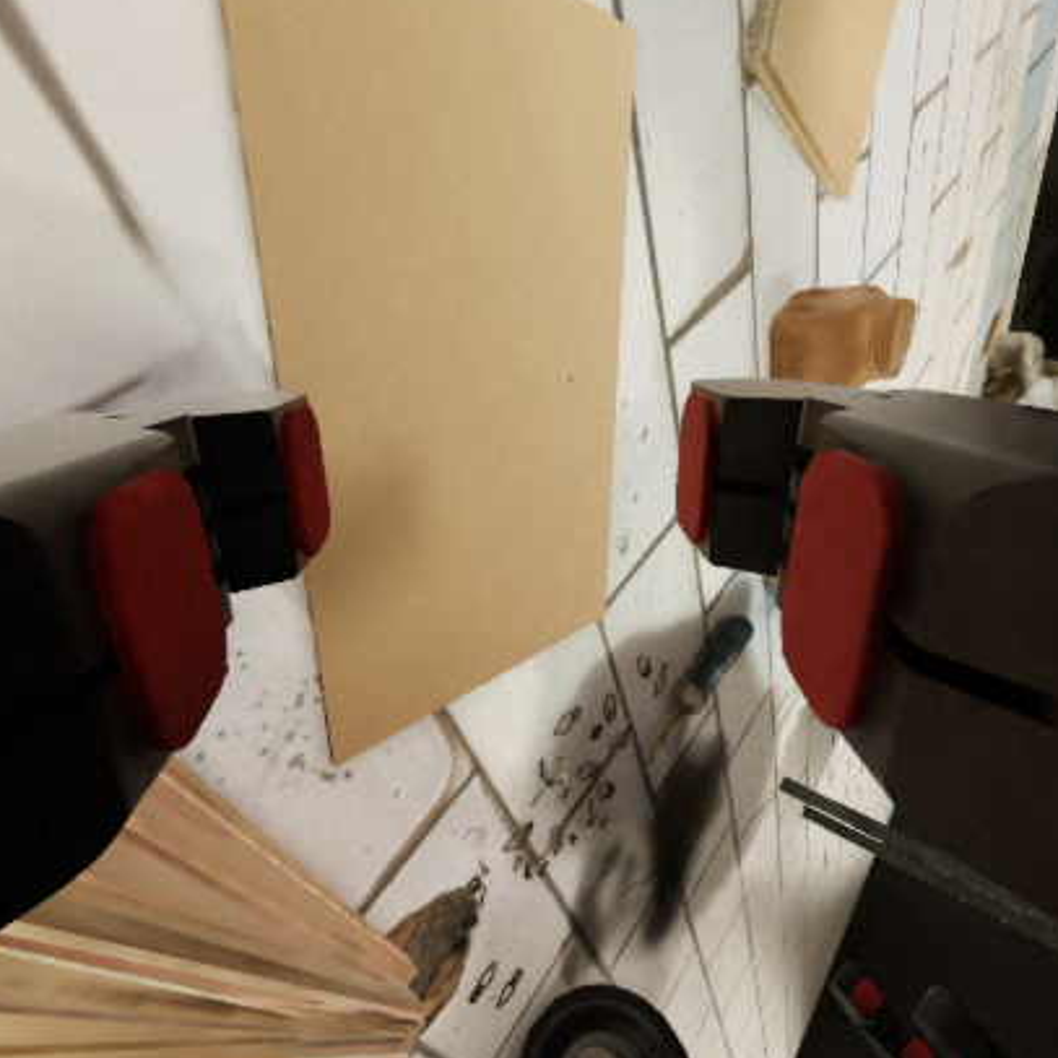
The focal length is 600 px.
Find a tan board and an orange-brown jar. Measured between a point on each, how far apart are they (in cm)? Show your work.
Tan board: at (380, 201), depth ≈ 22.6 cm
Orange-brown jar: at (833, 323), depth ≈ 47.2 cm
Difference in the image plane ≈ 30.5 cm
Depth difference = 47.2 - 22.6 = 24.6 cm
Distance = √(difference in the image plane² + depth difference²) = √(30.5² + 24.6²) = 39.2 cm
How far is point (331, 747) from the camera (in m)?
0.27
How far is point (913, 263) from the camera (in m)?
0.79
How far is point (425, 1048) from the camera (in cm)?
39.5
